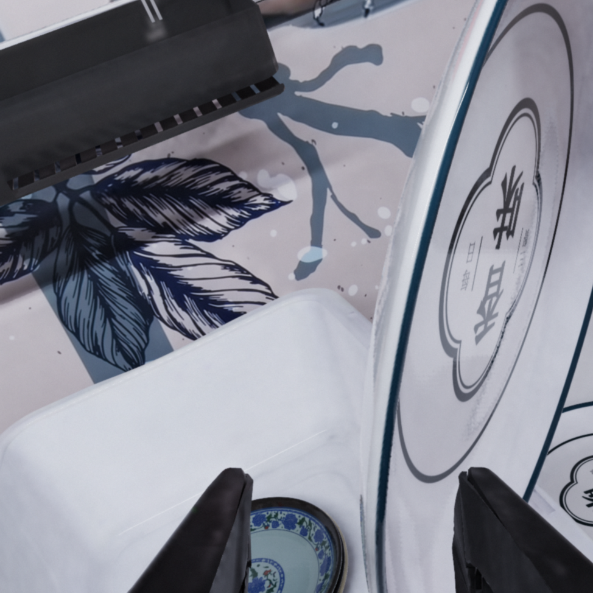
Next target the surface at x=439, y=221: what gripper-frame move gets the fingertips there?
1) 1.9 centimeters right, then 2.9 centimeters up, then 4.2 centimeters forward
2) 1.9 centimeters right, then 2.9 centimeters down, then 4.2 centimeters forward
1) 1.9 centimeters right, then 2.9 centimeters up, then 4.2 centimeters forward

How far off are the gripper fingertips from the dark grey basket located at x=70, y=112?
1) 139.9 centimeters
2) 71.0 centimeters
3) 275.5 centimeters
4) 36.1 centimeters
4) 36.1 centimeters

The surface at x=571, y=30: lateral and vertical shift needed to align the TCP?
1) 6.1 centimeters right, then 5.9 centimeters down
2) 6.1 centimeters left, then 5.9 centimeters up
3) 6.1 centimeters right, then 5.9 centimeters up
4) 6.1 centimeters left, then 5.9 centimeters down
3) 6.1 centimeters right, then 5.9 centimeters up

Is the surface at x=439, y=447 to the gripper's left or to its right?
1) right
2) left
1) right

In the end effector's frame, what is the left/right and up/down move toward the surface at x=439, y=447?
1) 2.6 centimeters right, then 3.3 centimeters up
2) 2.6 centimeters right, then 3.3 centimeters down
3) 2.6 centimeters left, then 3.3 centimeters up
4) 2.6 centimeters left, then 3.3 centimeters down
2) 2.6 centimeters right, then 3.3 centimeters down

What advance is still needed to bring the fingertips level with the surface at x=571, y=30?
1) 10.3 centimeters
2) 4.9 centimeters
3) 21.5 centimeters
1) 10.3 centimeters

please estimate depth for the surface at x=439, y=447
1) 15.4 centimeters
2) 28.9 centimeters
1) 15.4 centimeters

